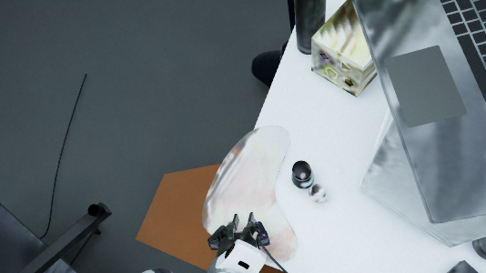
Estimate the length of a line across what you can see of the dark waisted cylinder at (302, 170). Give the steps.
Actual size ≈ 7.3 cm
Edge pixels: (302, 160), (302, 189)
Size in the image = 189 − 160 = 29 px
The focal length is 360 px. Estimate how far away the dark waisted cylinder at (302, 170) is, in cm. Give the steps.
Distance from the camera = focal length × actual size ÷ size in the image = 360 × 7.3 ÷ 29 = 90.6 cm
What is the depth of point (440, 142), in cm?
46.5
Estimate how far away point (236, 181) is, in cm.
95.0
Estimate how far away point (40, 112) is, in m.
2.02
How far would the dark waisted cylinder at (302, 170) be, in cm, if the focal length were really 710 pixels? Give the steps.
Distance from the camera = focal length × actual size ÷ size in the image = 710 × 7.3 ÷ 29 = 178.7 cm
